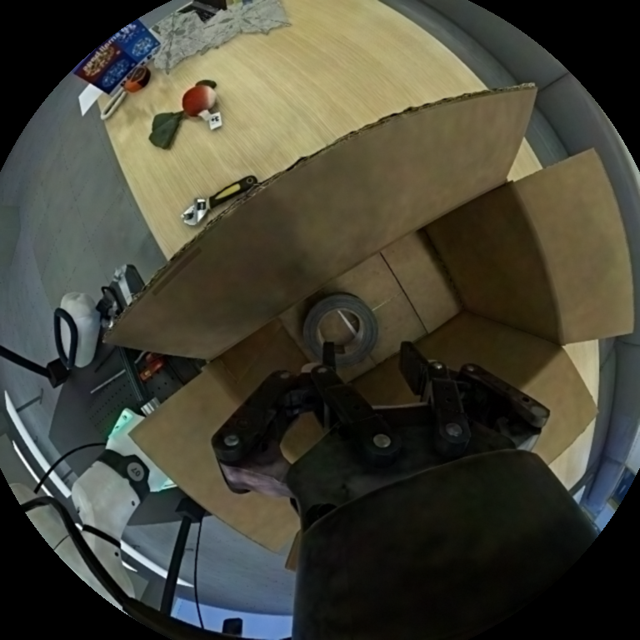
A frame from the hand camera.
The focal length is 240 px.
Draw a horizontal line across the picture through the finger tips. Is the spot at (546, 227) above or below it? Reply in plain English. The spot at (546, 227) appears above the finger tips in the picture.
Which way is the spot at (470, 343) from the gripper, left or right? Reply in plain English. The spot at (470, 343)? right.
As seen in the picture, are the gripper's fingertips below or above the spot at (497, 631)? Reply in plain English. The gripper's fingertips appear above the spot at (497, 631) in the picture.
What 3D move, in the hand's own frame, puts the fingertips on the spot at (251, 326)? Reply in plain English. The TCP reaches the spot at (251, 326) after a tool-frame translation of 85 millimetres left, 14 millimetres up and 17 millimetres forward.
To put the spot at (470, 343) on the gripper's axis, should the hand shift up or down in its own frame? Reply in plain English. For pointing at the spot at (470, 343), the required vertical shift in the end effector's frame is down.
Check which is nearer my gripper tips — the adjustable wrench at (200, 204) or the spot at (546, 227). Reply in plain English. Pretty sure it's the spot at (546, 227).
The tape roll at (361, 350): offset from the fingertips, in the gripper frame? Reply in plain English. It's 37 millimetres right, 99 millimetres down and 222 millimetres forward in the gripper's frame.
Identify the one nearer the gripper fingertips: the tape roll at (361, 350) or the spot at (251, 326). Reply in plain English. The spot at (251, 326) is nearest.
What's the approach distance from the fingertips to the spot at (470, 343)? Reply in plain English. Around 154 millimetres forward.
